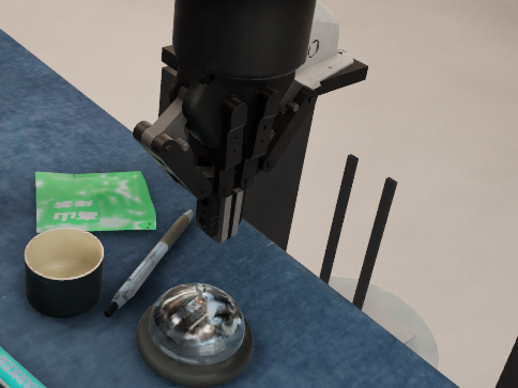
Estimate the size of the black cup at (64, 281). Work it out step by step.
Real size ≈ 6.8 cm
Endpoints: (64, 227), (64, 318)
Size in the image = 318 − 227 = 91 px
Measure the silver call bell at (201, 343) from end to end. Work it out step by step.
Real size ≈ 7.4 cm
Endpoints: (157, 299), (235, 377)
Size in the image = √((235 − 157)² + (377 − 299)²) = 110 px
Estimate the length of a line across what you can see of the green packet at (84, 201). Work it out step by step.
Real size ≈ 10.1 cm
Endpoints: (36, 202), (150, 200)
Size in the image = √((150 − 36)² + (202 − 200)²) = 114 px
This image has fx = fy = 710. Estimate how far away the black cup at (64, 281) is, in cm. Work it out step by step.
Depth = focal length × real size / size in the image = 710 × 6.8 / 91 = 53.1 cm
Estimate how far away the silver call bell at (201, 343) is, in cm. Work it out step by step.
Depth = focal length × real size / size in the image = 710 × 7.4 / 110 = 47.8 cm
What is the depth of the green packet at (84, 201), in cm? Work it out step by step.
Depth = focal length × real size / size in the image = 710 × 10.1 / 114 = 62.9 cm
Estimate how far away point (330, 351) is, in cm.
51.0
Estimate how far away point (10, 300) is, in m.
0.526
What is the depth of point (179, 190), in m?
0.666
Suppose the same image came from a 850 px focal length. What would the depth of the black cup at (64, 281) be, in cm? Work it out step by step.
Depth = focal length × real size / size in the image = 850 × 6.8 / 91 = 63.5 cm
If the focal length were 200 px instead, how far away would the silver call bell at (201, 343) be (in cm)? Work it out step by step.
Depth = focal length × real size / size in the image = 200 × 7.4 / 110 = 13.5 cm
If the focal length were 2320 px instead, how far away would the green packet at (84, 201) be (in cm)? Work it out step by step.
Depth = focal length × real size / size in the image = 2320 × 10.1 / 114 = 205.5 cm
